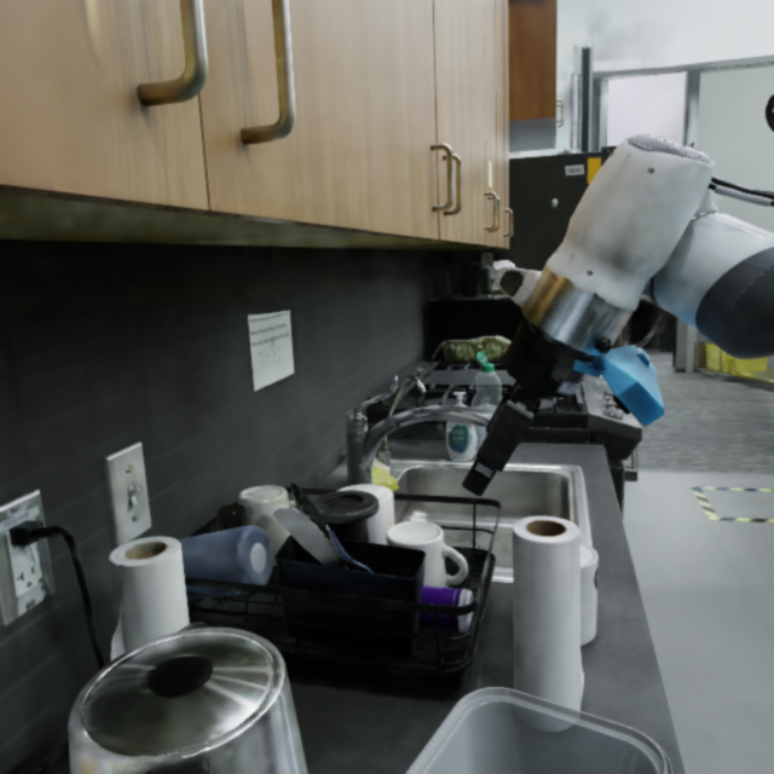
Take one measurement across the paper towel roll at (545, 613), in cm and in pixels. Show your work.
True size ≈ 6.5 cm
Endpoints: (514, 614), (580, 613)
Size in pixels = √((580 - 514)² + (614 - 613)²) = 66 px
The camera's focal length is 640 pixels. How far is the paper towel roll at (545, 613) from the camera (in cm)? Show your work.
Distance = focal length · true size / size in pixels = 640 · 6.5 / 66 = 63.0 cm
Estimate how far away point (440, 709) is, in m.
0.684
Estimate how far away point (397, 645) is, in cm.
69.6
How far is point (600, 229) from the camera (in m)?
0.513
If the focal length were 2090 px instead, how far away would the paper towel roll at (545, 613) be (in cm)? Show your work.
Distance = focal length · true size / size in pixels = 2090 · 6.5 / 66 = 205.8 cm
